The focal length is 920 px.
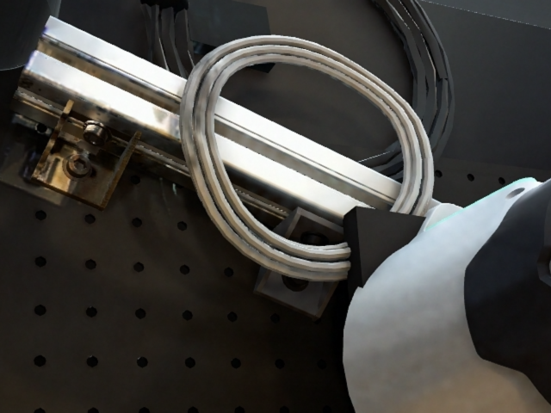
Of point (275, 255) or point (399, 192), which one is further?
point (399, 192)

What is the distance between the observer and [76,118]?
0.478m

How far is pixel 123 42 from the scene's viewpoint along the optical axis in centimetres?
54.3

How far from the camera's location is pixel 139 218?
491 millimetres

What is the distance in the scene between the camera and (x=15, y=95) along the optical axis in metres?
0.471

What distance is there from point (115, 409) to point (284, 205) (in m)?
0.140

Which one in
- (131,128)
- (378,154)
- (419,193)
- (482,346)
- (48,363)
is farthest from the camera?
(378,154)

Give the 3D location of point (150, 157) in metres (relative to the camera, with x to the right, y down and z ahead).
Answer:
(-0.067, -0.026, 0.491)

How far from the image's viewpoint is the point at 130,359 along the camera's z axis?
0.457 metres

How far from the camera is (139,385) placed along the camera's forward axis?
0.453 metres

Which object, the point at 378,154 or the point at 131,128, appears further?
the point at 378,154

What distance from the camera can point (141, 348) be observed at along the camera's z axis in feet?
1.515

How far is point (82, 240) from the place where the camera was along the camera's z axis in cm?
47.2

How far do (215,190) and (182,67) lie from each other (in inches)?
4.40

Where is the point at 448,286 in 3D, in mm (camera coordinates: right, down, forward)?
(76, 35, 403)

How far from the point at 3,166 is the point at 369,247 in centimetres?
19.3

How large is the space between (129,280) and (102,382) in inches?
2.20
